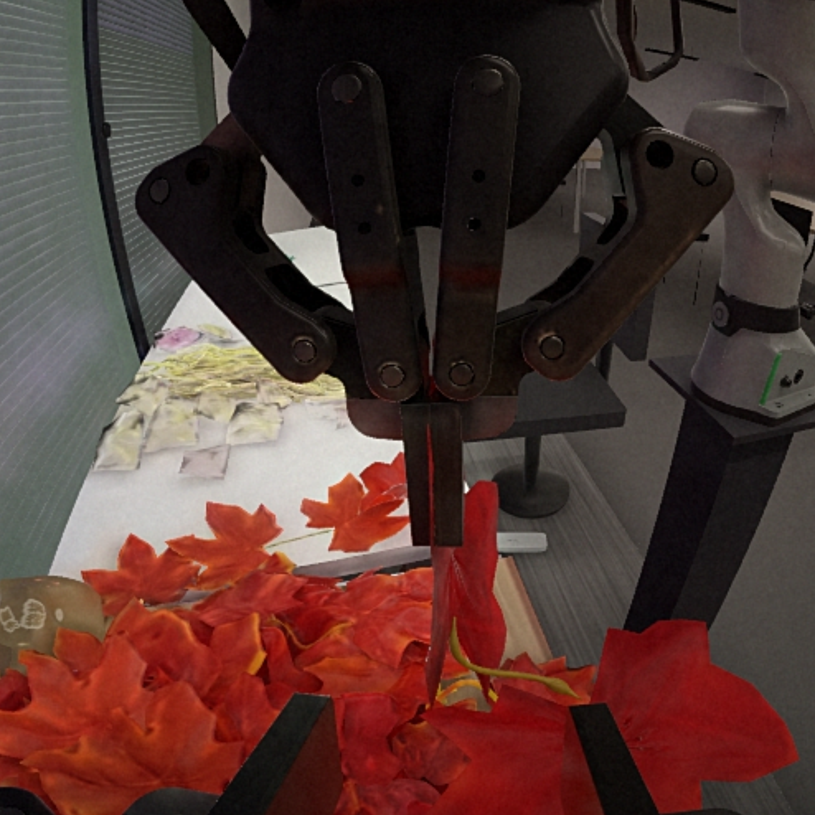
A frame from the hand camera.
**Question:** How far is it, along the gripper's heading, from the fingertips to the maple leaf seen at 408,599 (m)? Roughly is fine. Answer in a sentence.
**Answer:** Along the tool axis, the maple leaf seen at 408,599 sits beyond the tool tip by 0.33 metres.

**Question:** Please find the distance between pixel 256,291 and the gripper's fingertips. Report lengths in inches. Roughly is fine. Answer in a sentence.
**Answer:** The distance from the fingertips to pixel 256,291 is 4 inches.

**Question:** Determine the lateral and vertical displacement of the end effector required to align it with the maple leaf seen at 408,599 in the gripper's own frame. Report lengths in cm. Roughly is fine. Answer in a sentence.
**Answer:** To line the gripper up with the maple leaf seen at 408,599 in its own frame, it should move 5 centimetres to the left and 8 centimetres down.

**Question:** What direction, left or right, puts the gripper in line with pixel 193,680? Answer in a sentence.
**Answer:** Pixel 193,680 lies to the gripper's left.

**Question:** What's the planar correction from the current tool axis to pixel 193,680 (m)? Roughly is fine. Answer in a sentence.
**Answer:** Aligning the claw with pixel 193,680 in gripper coordinates takes 0.19 metres to the left and 0.12 metres down.

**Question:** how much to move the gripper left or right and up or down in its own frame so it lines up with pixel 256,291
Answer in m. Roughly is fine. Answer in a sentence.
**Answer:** The alignment correction needed for pixel 256,291 in the end effector's frame is 0.04 metres to the left and 0.08 metres up.

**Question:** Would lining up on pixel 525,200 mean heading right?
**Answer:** yep

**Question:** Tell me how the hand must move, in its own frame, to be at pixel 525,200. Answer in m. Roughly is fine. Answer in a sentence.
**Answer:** Measured from the fingertips in gripper coordinates, pixel 525,200 lies 0.01 metres to the right, 0.10 metres up and 0.01 metres forward.

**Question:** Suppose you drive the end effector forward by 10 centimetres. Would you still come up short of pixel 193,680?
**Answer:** yep

